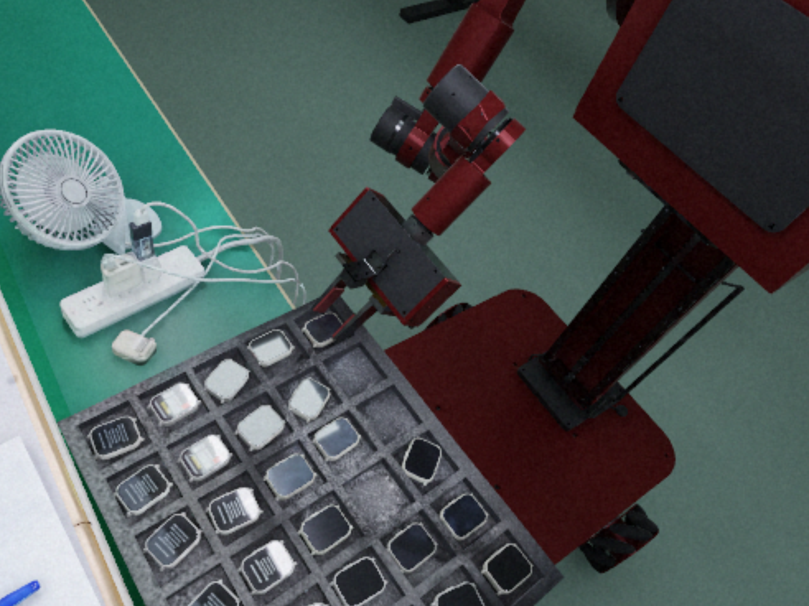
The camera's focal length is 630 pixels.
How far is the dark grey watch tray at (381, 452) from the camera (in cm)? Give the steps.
Physical size: about 36.7 cm
Edge pixels: (140, 596), (456, 443)
Size in the image = sqrt((456 - 140)^2 + (596 - 443)^2) = 351 px
Depth = focal length * physical size / size in the image = 630 * 36.7 / 351 = 65.9 cm
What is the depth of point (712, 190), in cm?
66.4
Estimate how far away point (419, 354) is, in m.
1.40
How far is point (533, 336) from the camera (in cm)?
148.1
